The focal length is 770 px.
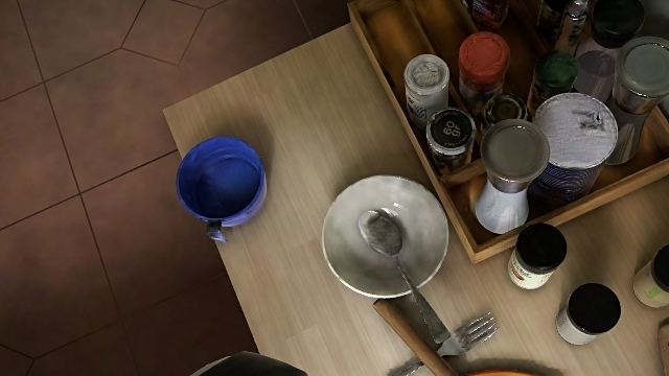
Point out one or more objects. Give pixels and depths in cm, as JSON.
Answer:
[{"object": "blue container", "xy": [234, 189], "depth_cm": 96.7}]

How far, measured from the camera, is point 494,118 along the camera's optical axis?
0.865 m

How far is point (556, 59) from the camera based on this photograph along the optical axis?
85.2cm

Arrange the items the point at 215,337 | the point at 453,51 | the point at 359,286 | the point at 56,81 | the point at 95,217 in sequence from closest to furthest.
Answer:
the point at 359,286
the point at 453,51
the point at 215,337
the point at 95,217
the point at 56,81

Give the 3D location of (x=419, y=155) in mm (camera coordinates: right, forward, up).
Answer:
(103, 938, 40)

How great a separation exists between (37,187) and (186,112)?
3.924 ft

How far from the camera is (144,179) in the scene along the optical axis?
2016 mm

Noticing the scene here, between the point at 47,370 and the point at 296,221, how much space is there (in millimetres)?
1211

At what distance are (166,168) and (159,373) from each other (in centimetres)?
52.2

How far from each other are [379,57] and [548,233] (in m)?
0.304

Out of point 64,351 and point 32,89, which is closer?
point 64,351

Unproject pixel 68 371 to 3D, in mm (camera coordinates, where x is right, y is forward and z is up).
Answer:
(-645, 1877, -445)

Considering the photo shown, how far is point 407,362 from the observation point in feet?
2.873

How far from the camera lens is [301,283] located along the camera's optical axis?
921mm

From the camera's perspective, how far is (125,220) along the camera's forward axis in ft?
6.513

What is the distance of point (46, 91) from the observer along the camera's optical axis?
2141 mm

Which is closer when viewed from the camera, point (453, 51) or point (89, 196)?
point (453, 51)

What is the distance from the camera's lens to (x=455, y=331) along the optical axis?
0.878 m
